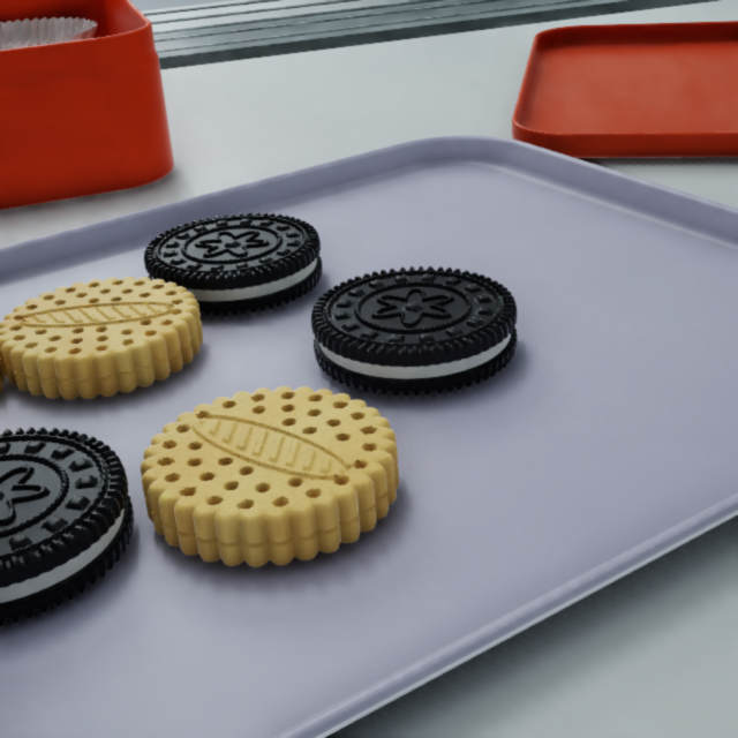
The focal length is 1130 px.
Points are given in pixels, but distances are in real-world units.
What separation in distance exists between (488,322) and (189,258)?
3.63 inches

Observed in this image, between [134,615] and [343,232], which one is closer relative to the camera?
[134,615]

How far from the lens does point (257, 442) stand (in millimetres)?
218

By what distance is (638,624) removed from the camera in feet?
0.61

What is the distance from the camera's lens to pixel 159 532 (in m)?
0.21

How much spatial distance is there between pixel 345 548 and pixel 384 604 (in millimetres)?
18

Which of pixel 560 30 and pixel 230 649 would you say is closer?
pixel 230 649

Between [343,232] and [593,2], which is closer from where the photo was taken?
[343,232]

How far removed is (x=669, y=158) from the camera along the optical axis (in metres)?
0.40

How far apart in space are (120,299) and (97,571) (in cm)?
10.3

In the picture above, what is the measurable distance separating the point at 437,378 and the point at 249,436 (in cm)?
5.1

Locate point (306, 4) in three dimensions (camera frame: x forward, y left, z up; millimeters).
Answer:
(662, 37, 214)

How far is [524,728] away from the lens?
16.9 centimetres

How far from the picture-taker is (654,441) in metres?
0.23

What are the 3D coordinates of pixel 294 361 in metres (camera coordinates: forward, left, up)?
(0.274, 0.018, 0.002)

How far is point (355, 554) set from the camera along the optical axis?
20.5 centimetres

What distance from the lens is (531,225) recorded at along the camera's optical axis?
0.34m
